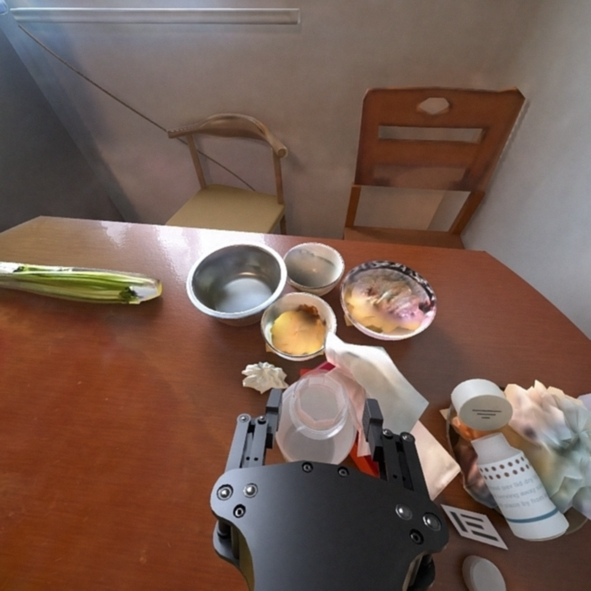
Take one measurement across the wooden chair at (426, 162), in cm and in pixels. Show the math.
True span ≈ 45.7 cm
Opposite edges: (357, 152), (493, 172)
Span in pixels = √((493 − 357)² + (172 − 152)²) = 137 px
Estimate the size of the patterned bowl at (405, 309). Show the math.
True span ≈ 15.0 cm
Opposite edges: (341, 300), (436, 300)
Span in pixels = 436 − 341 = 95 px
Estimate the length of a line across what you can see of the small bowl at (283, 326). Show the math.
True span ≈ 11.3 cm
Opposite edges: (261, 326), (336, 326)
Span in pixels = 336 − 261 = 75 px
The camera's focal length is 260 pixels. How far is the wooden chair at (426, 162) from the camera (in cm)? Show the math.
Depth = focal length × true span ÷ span in pixels = 260 × 45.7 ÷ 137 = 86.7 cm
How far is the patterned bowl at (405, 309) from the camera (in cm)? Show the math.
Depth = focal length × true span ÷ span in pixels = 260 × 15.0 ÷ 95 = 41.1 cm
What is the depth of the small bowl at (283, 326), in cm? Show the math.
Depth = focal length × true span ÷ span in pixels = 260 × 11.3 ÷ 75 = 39.2 cm
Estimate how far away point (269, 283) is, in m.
0.517
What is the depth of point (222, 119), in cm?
104.9
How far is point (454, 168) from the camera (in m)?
0.886
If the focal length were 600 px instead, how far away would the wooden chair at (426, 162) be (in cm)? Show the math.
Depth = focal length × true span ÷ span in pixels = 600 × 45.7 ÷ 137 = 200.1 cm
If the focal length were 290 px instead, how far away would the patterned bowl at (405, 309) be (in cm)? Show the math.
Depth = focal length × true span ÷ span in pixels = 290 × 15.0 ÷ 95 = 45.8 cm
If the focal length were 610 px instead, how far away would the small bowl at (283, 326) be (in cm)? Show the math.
Depth = focal length × true span ÷ span in pixels = 610 × 11.3 ÷ 75 = 91.9 cm
